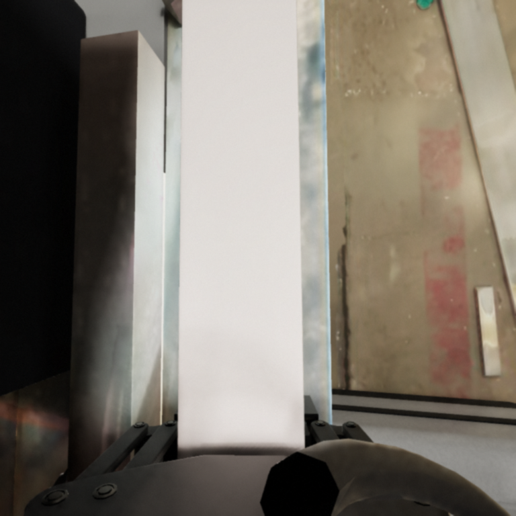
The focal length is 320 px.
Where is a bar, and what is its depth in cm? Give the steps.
Pixel: (240, 400)
Edge pixels: (179, 229), (300, 229)
Apparent span = 300 - 179 = 121 px
True span ~ 3.9 cm
Depth = focal length * true span / apparent span = 320 * 3.9 / 121 = 10.3 cm
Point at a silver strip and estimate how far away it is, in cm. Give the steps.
Pixel: (485, 326)
Edge pixels: (483, 286), (491, 375)
Apparent span = sqrt((491 - 483)**2 + (375 - 286)**2) = 89 px
True span ~ 23.2 cm
Depth = focal length * true span / apparent span = 320 * 23.2 / 89 = 83.4 cm
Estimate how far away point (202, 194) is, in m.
0.103
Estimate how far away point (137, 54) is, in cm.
15.3
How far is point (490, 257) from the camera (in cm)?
85.9
